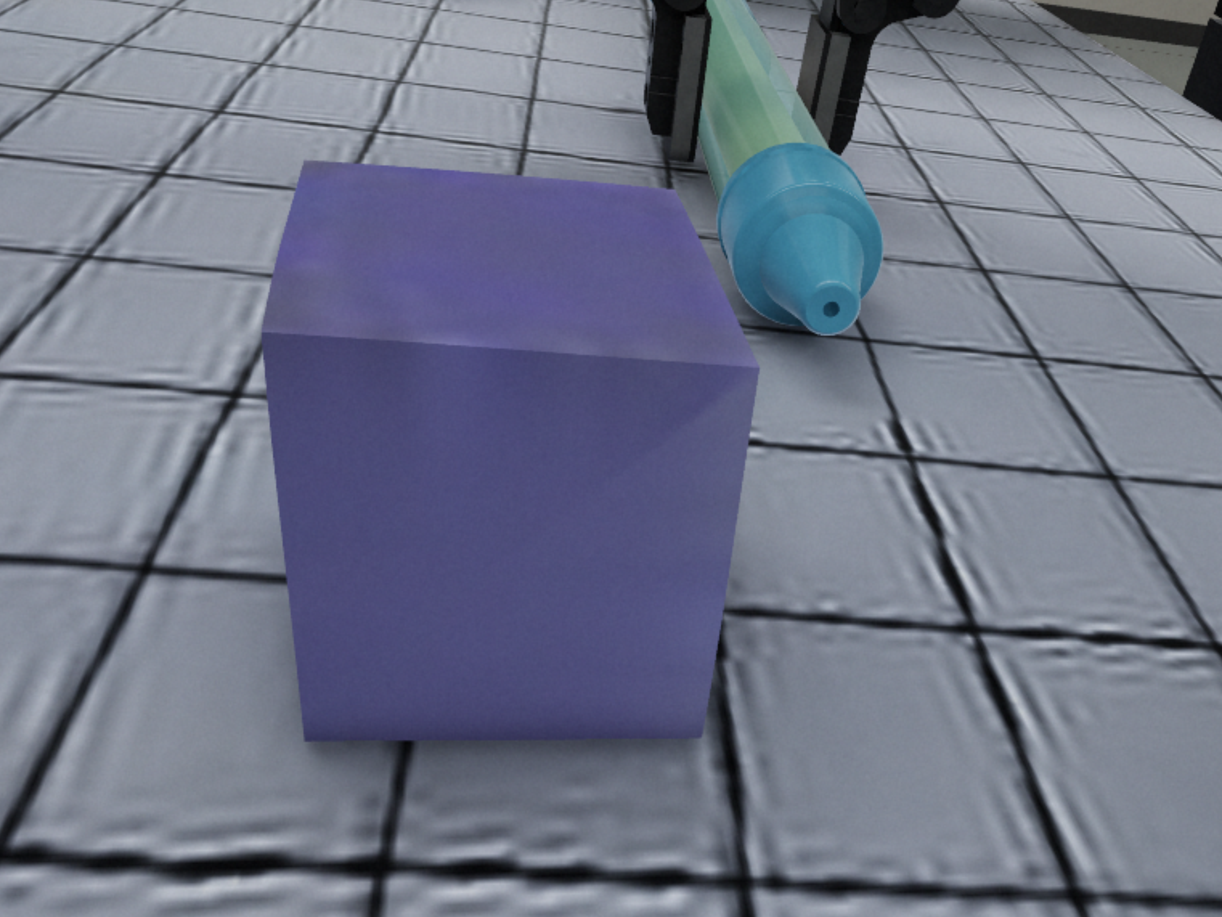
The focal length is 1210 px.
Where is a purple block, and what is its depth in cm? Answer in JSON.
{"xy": [460, 325], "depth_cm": 12.0}
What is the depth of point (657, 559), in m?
0.135
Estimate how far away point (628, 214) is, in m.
0.154
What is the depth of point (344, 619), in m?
0.133
